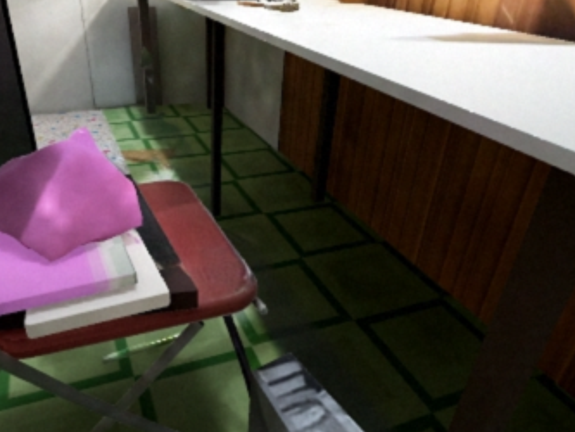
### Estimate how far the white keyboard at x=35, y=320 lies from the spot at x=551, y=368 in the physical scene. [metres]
1.1m

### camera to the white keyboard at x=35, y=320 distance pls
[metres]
0.5m

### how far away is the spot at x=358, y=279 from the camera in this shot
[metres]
1.4m

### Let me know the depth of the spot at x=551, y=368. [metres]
1.1m

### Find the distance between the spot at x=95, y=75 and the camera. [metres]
2.5m

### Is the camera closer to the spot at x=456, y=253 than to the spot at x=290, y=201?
Yes

